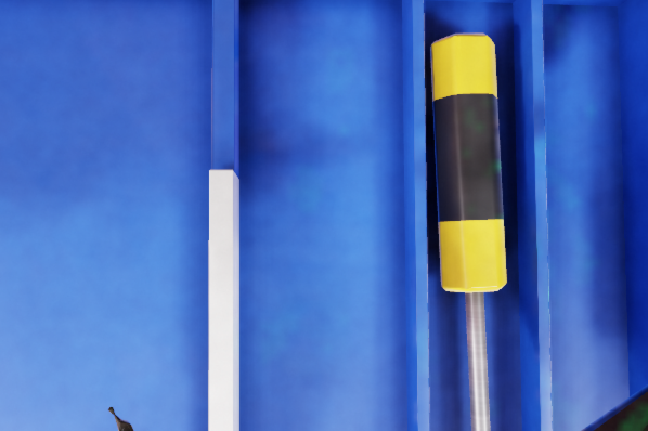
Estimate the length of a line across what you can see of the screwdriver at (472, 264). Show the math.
Real size ≈ 1.6 cm
Endpoints: (440, 266), (505, 263)
Size in the image = √((505 − 440)² + (266 − 263)²) = 65 px
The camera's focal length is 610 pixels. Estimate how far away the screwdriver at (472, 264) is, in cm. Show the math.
Distance from the camera = focal length × real size ÷ size in the image = 610 × 1.6 ÷ 65 = 15.0 cm
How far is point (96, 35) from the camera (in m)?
0.151
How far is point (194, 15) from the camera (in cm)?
15.4
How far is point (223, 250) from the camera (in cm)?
13.2
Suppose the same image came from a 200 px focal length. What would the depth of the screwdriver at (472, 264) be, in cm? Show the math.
Distance from the camera = focal length × real size ÷ size in the image = 200 × 1.6 ÷ 65 = 4.9 cm
